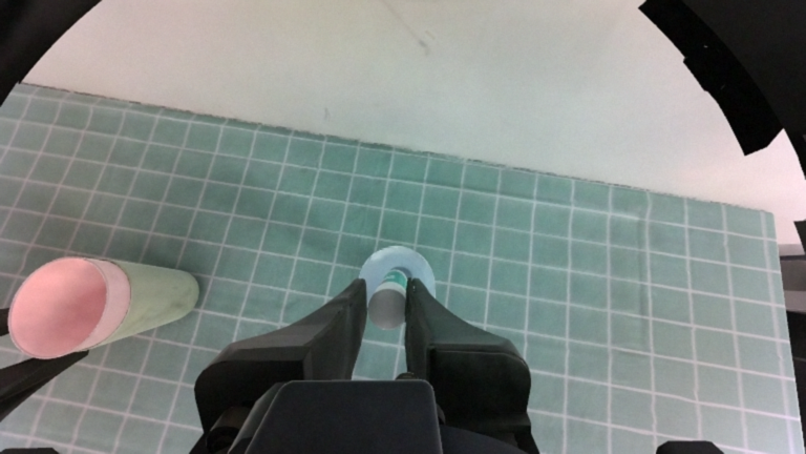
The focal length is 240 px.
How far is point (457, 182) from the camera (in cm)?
31.0
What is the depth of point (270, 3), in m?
0.169
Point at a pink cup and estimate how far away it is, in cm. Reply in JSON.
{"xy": [91, 302], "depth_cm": 23.0}
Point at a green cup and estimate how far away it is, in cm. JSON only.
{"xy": [151, 298], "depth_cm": 22.2}
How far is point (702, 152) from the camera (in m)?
0.229
